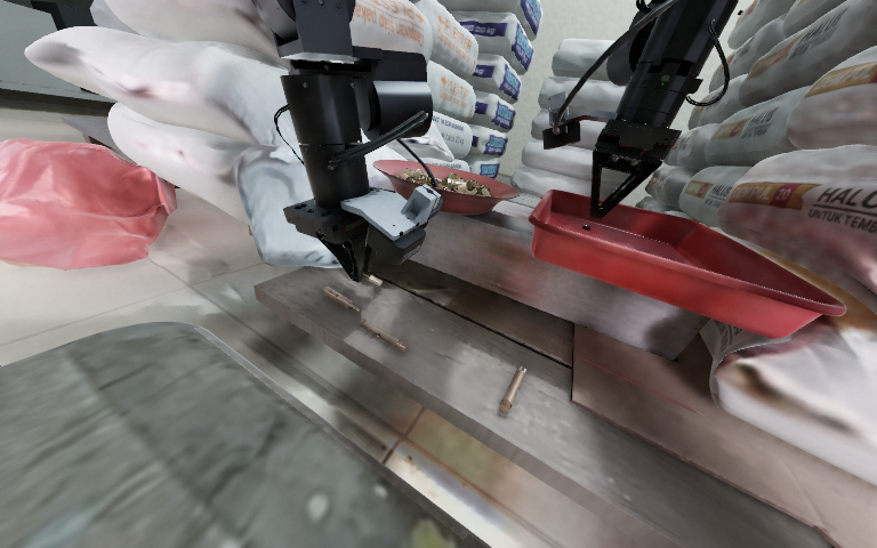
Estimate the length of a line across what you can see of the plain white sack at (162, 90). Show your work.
Actual size ≈ 13.2 cm
Edges: (155, 122), (173, 43)
Apparent size = √((173 - 155)² + (122 - 43)²) = 81 px
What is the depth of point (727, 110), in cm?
73.6
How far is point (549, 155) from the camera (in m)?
1.214
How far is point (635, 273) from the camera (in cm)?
23.9
